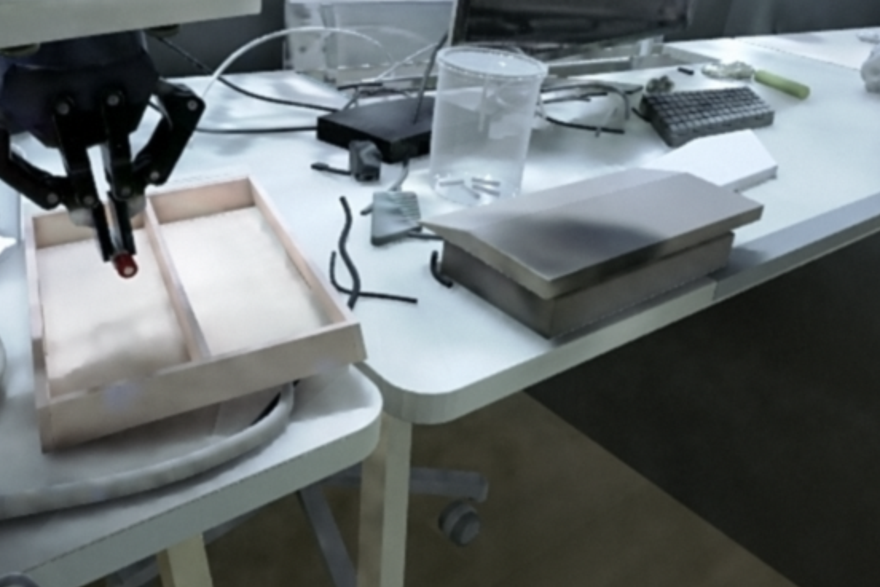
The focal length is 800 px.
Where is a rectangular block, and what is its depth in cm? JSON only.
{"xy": [526, 307], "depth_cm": 59.0}
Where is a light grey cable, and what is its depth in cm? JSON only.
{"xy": [102, 485], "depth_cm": 39.2}
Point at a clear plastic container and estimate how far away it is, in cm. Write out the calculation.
Location: (469, 144)
Opposite edges: (432, 132), (527, 145)
Size in the image = sqrt((527 - 432)^2 + (145 - 132)^2) = 96 px
Actual size ≈ 9.5 cm
Distance = focal length * actual size / size in the image = 800 * 9.5 / 96 = 79.2 cm
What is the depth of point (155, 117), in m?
0.952
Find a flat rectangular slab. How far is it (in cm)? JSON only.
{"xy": [574, 246], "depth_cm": 61.4}
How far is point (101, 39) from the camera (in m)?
0.407
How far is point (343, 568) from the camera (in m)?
1.140
